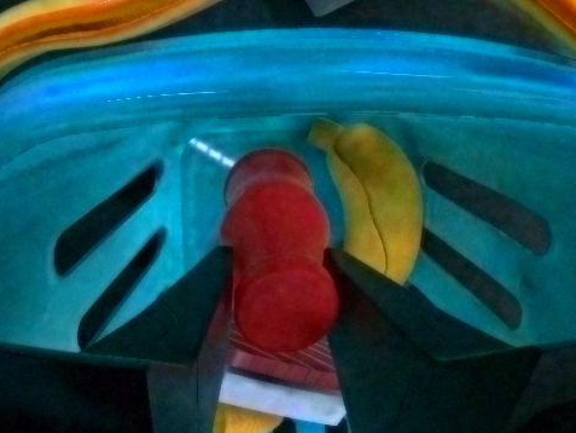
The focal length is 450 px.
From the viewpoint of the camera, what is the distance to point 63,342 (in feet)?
0.387

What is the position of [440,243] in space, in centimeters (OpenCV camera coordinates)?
(7.9, 1.5, 22.5)

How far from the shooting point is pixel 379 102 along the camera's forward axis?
0.062m

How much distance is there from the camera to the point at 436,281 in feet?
0.645

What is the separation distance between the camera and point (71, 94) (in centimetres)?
5.6

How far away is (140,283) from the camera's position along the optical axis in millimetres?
178

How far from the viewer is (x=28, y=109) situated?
55mm

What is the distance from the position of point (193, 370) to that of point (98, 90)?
0.132 feet

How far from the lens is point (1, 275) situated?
3.40 inches

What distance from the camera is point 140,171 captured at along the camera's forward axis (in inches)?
6.49

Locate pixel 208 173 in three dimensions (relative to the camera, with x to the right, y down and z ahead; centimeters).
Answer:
(-3.5, -1.9, 19.5)
